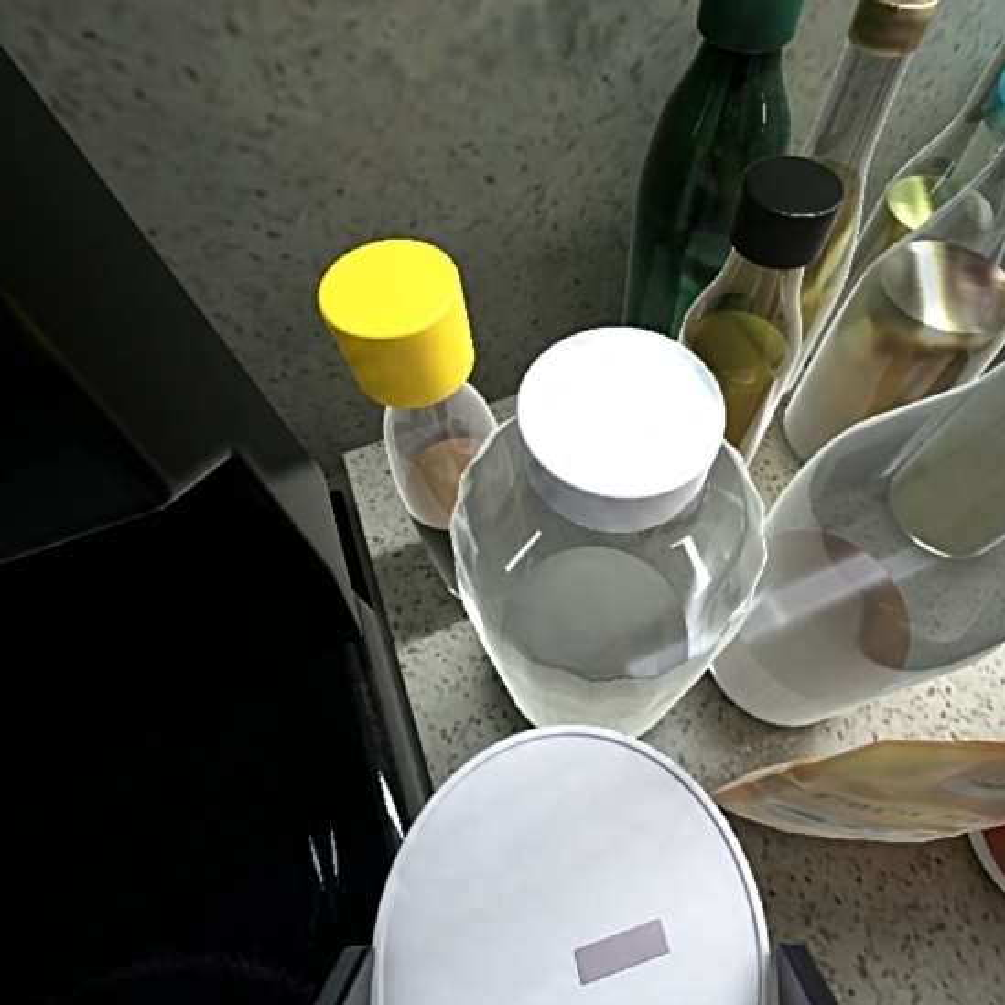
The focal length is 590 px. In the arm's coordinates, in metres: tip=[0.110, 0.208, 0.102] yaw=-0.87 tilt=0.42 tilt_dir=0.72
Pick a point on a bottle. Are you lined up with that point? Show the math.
Bottle: pixel (960, 270)
Where the gripper would land: (574, 888)
Offset right in the image ≈ 0.150 m
Offset up in the image ≈ 0.209 m
Image right, in the arm's axes = (cos(yaw), sin(yaw)) = (cos(-0.87), sin(-0.87)) = (0.645, -0.764)
Image up, in the arm's axes = (-sin(yaw), cos(yaw)) = (0.764, 0.645)
Move = offset right · image right + offset up · image up = 0.150 · (0.645, -0.764) + 0.209 · (0.764, 0.645) = (0.256, 0.020) m
New position = tip + move = (0.110, 0.208) + (0.256, 0.020) = (0.366, 0.228) m
Length of the move = √(0.256² + 0.020²) = 0.257 m
Lined up (within 0.02 m)? 0.257 ≥ 0.02, so no
